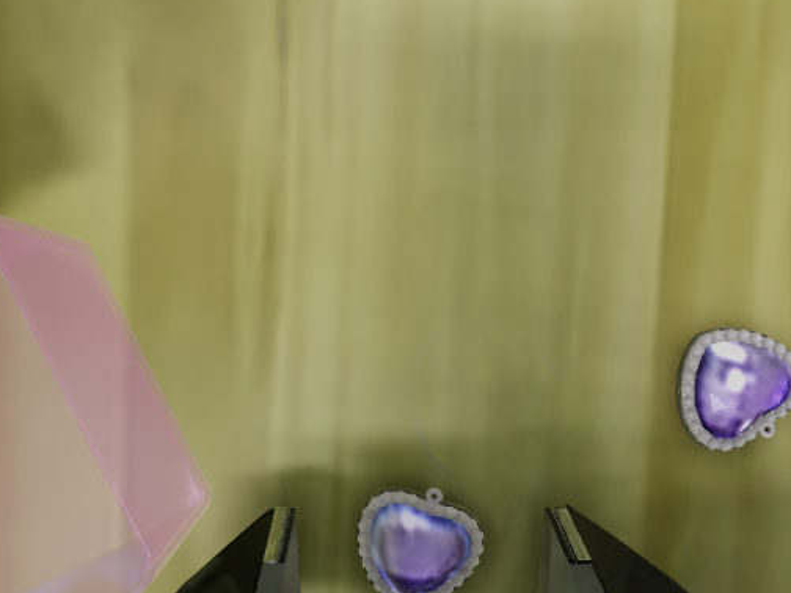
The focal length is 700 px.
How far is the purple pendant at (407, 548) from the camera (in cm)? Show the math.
True size ≈ 3.3 cm
Edges: (358, 548), (483, 548)
Size in the image = 483 - 358 = 125 px
Distance from the camera = focal length * true size / size in the image = 700 * 3.3 / 125 = 18.5 cm
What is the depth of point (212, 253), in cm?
18.4
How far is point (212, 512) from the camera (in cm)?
18.7
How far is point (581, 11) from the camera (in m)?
0.182
